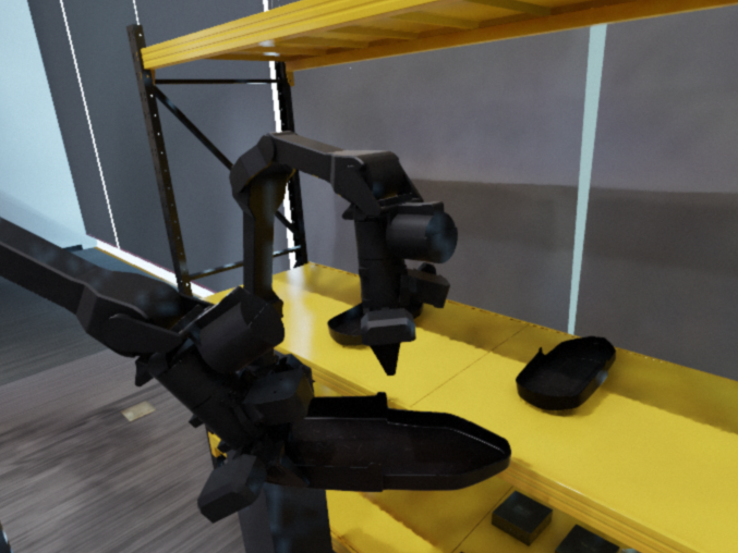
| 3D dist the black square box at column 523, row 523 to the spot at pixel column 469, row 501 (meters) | 0.180 |
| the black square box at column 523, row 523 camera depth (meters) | 1.259 |
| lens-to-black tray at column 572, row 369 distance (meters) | 1.039 |
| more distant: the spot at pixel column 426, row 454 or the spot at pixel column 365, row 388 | spot at pixel column 365, row 388 |
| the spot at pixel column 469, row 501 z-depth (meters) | 1.397 |
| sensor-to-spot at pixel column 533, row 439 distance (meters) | 0.844 |
